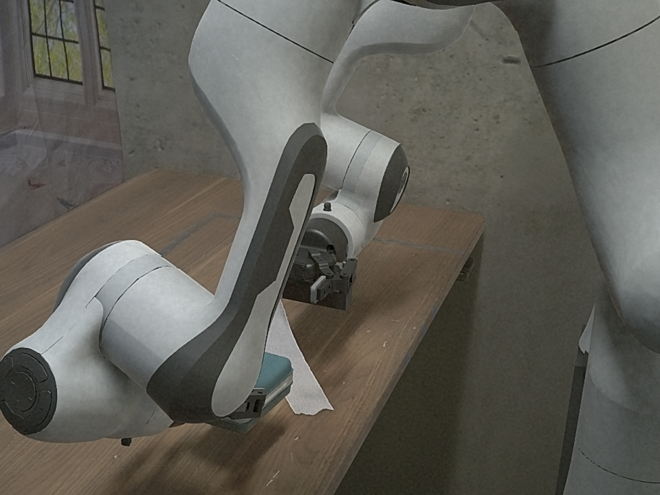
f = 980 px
**Do you think the surface at (256, 411) or the surface at (451, 139) is closer to the camera?**
surface at (256, 411)

**Is distance camera to the surface at (551, 210) smaller than 40 inches? Return a boolean.**
False

**What's the camera's distance to the surface at (430, 176)? Report lengths in inches. Number only.**
76.4

**Looking at this photo, what's the depth of the surface at (251, 128)? Report lengths in inches. Number only.**
29.0

**Is the surface at (229, 414) nearer than 70 inches to the camera or not? Return a boolean.**
True

**depth from camera for the surface at (246, 146)
Report lengths in inches. Number only.**
29.1

